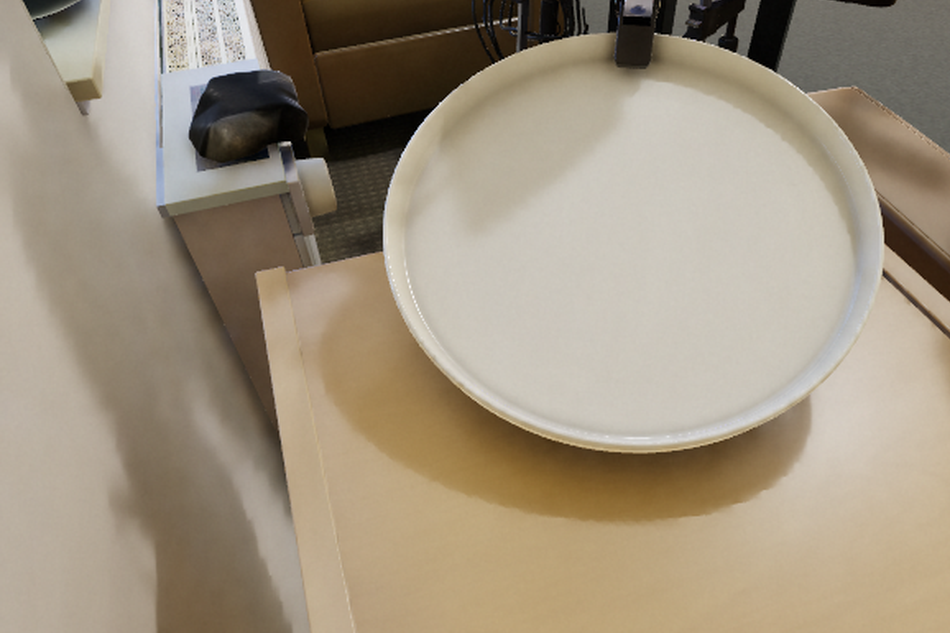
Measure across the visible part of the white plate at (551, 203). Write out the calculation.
Physical span: about 26.7 cm
Opposite edges: (383, 242), (883, 242)
Span in the image = 883 - 383 = 500 px
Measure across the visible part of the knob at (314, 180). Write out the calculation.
Physical span: about 6.0 cm
Opposite edges: (309, 159), (324, 213)
Span in the image = sqrt((324 - 309)^2 + (213 - 159)^2) = 56 px
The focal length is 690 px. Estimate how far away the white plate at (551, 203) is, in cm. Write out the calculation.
Distance = focal length * physical span / span in the image = 690 * 26.7 / 500 = 36.8 cm
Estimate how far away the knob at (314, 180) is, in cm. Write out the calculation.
Distance = focal length * physical span / span in the image = 690 * 6.0 / 56 = 73.9 cm
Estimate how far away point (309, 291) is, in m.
0.431
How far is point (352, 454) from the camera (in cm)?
35.0
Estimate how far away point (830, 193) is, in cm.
38.5
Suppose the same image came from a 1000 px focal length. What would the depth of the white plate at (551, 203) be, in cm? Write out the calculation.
Distance = focal length * physical span / span in the image = 1000 * 26.7 / 500 = 53.4 cm
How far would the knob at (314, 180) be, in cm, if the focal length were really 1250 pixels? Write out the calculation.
Distance = focal length * physical span / span in the image = 1250 * 6.0 / 56 = 133.9 cm
